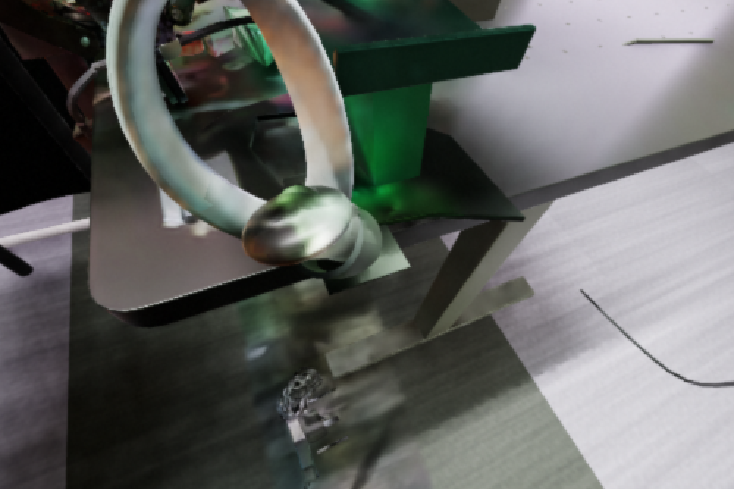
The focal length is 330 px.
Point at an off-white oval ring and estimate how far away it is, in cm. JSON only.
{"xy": [253, 219], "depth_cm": 12.9}
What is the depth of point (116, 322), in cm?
98.1
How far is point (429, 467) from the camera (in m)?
0.856
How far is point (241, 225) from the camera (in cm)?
13.7
